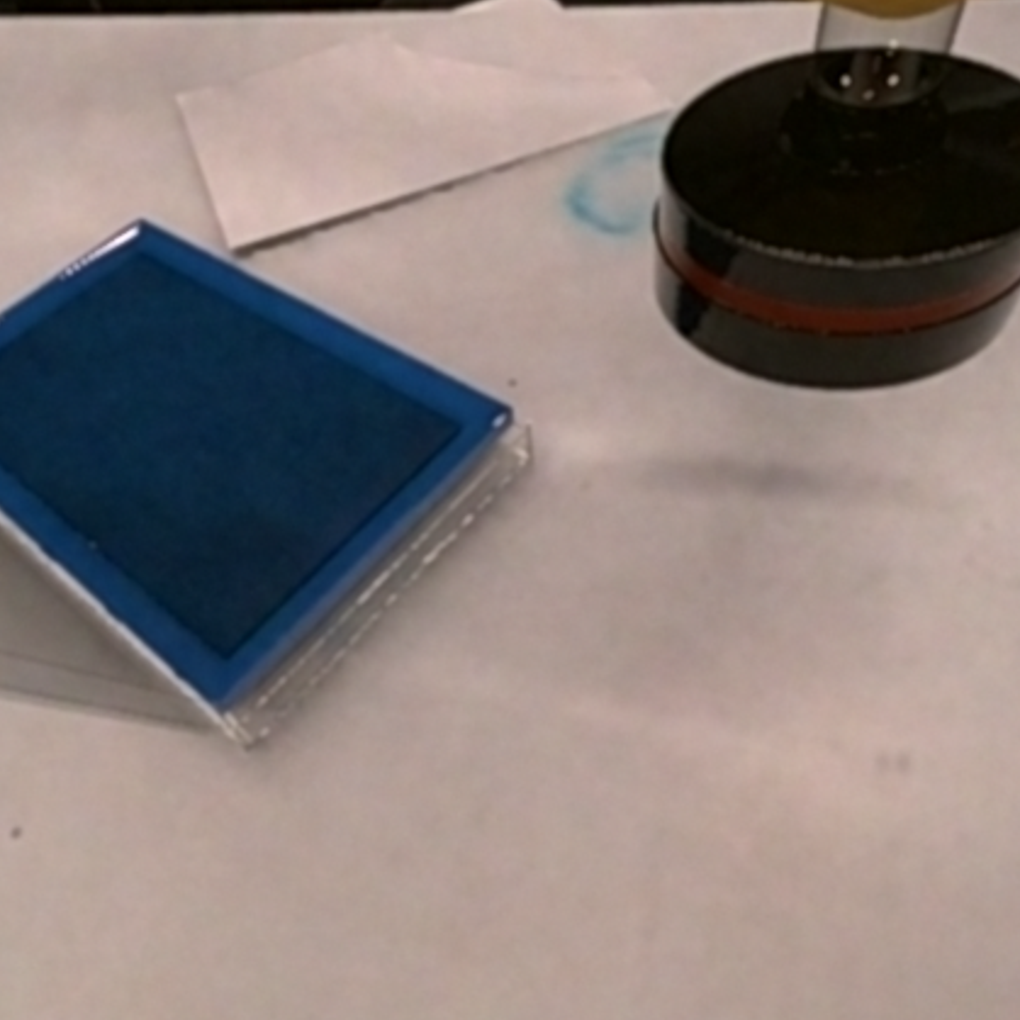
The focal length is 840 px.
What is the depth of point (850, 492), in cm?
17.1
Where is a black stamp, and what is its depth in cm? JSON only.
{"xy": [797, 188], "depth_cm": 11.1}
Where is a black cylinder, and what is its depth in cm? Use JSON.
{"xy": [914, 349], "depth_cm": 11.2}
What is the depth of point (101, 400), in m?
0.20
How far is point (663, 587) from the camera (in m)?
0.17
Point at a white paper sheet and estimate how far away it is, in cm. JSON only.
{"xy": [332, 157], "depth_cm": 27.0}
